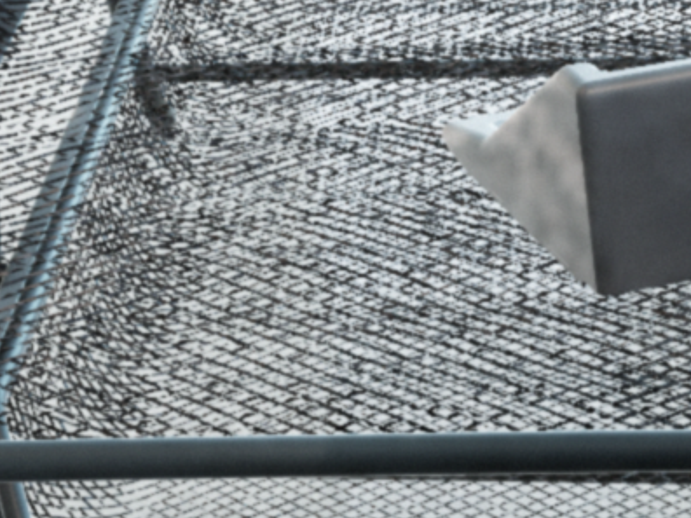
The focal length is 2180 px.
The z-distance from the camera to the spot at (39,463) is 304 millimeters.
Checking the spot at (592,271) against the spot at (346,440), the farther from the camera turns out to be the spot at (346,440).
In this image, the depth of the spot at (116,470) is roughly 303 millimeters.
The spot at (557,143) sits 210 millimeters from the camera.
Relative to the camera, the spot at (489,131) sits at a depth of 257 millimeters.
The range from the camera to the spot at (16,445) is 306 millimeters.
